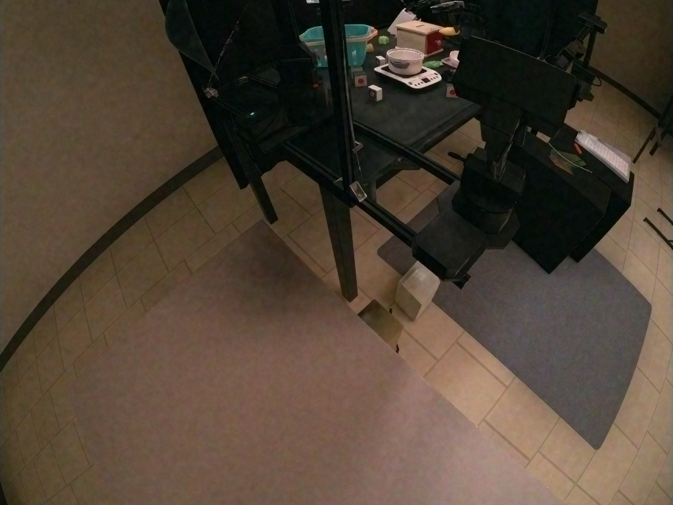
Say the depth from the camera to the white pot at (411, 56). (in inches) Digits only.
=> 30.7
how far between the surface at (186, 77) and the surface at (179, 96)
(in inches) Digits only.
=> 4.9
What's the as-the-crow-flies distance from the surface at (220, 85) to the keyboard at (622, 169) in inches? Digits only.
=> 70.1
